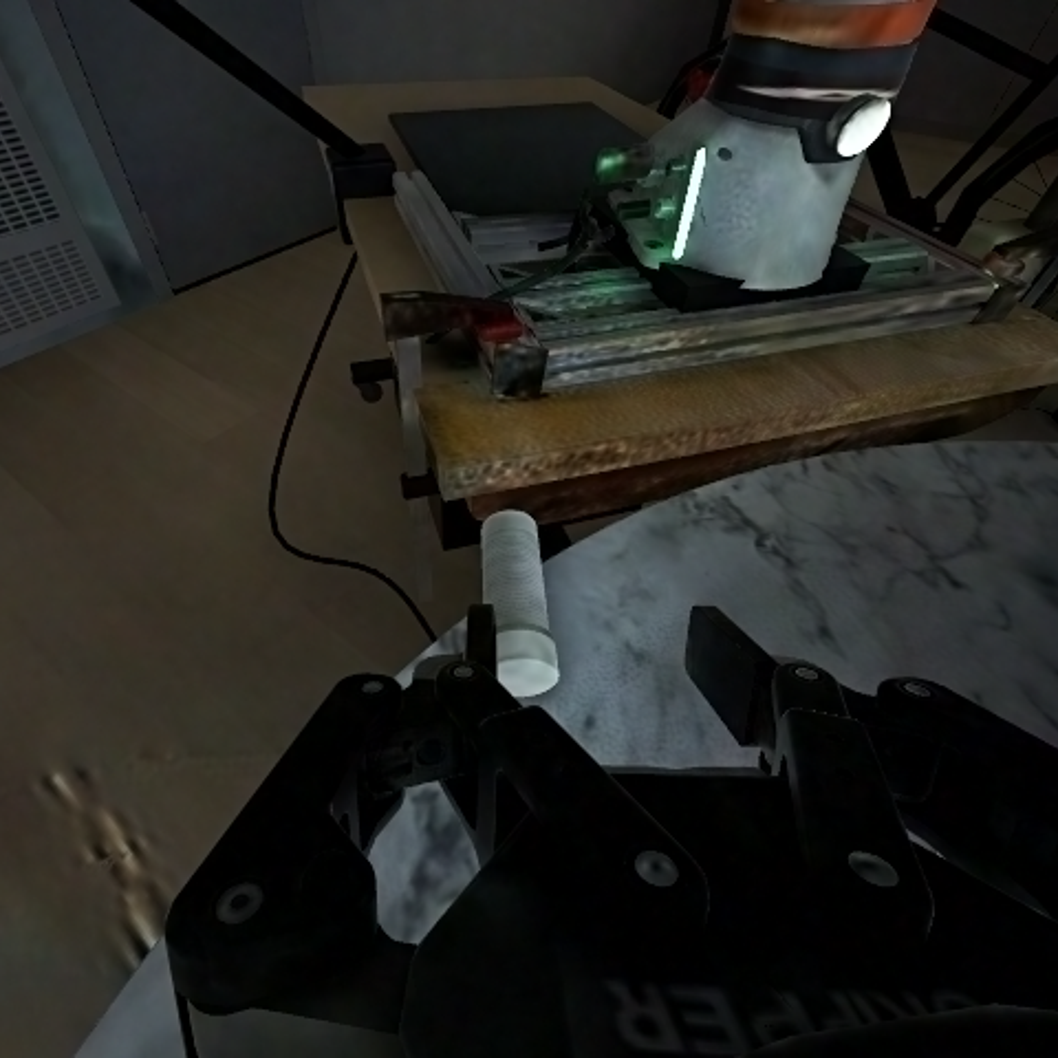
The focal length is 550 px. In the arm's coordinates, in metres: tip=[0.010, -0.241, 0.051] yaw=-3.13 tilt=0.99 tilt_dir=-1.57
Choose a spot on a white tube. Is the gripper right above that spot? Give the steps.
White tube: at (512, 543)
Spot straight below the gripper: (552, 731)
Gap right in the image ≈ -0.015 m
Gap up in the image ≈ 0.078 m
Image right, in the arm's axes = (cos(yaw), sin(yaw)) = (cos(-3.13), sin(-3.13)) = (-1.000, -0.012)
Image up, in the arm's axes = (-sin(yaw), cos(yaw)) = (0.012, -1.000)
Move = gap right × image right + gap up × image up = -0.015 × (-1.000, -0.012) + 0.078 × (0.012, -1.000) = (0.016, -0.078) m
New position = tip + move = (0.010, -0.241) + (0.016, -0.078) = (0.026, -0.319) m
Length of the move = √(0.016² + (-0.078)²) = 0.080 m
Lined up (within 0.02 m)? 0.080 ≥ 0.02, so no
